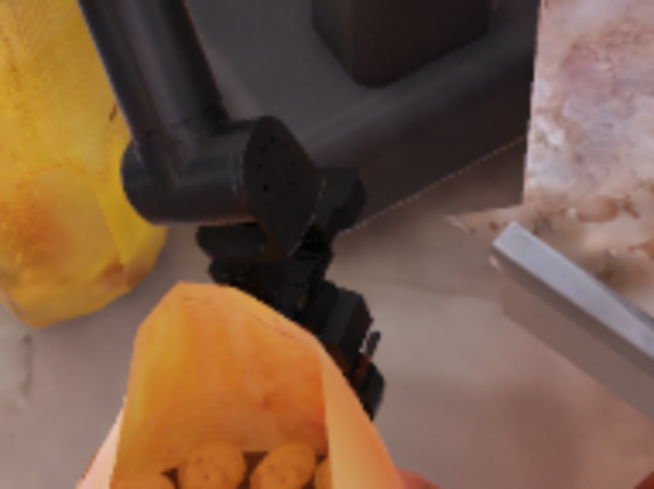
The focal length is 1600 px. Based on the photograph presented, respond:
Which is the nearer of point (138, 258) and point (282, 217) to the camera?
point (282, 217)

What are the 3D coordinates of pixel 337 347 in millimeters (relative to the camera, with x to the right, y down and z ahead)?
(8, 82, 1298)

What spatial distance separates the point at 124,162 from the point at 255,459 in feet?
1.445

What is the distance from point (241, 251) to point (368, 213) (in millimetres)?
671

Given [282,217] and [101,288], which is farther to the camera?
[101,288]

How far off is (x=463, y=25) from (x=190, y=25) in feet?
2.149

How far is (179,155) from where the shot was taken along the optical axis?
1.160 meters

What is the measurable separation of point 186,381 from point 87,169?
417 millimetres

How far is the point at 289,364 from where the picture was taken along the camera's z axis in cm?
128.3

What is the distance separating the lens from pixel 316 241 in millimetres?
1314

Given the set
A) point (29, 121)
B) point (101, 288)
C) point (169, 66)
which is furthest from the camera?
point (101, 288)

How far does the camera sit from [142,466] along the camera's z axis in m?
1.513

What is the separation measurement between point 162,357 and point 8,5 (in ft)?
1.279

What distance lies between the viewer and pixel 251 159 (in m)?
1.141

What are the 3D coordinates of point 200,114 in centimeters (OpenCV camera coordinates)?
(-9.2, -9.5, 115.8)

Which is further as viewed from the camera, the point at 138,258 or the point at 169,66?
the point at 138,258

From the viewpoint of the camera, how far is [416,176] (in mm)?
1857

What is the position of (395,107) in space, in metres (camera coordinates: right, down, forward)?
(0.074, -0.150, 1.760)

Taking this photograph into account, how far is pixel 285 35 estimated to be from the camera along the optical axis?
71.04 inches

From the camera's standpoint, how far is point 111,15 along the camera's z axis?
44.16 inches

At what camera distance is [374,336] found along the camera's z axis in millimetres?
1330

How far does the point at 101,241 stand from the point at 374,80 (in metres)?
0.361

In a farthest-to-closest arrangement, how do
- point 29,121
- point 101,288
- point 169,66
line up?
point 101,288, point 29,121, point 169,66
